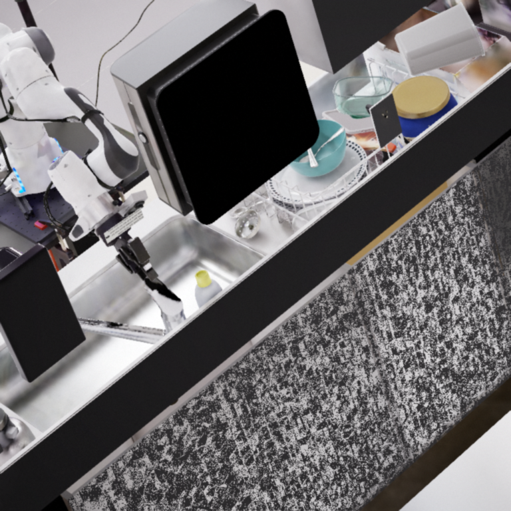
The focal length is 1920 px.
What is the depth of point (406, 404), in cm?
503.1
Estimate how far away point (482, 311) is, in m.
5.108
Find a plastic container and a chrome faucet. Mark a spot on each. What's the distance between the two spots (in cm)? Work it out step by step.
Plastic container: at (437, 45), depth ≈ 490.7 cm
Chrome faucet: at (118, 330), depth ≈ 446.7 cm
Offset across the image ≈ 105.8 cm
Depth offset = 490.7 - 446.7 = 44.0 cm
Straight-line distance = √(offset across the image² + depth offset²) = √(105.8² + 44.0²) = 114.6 cm
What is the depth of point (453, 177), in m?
4.967
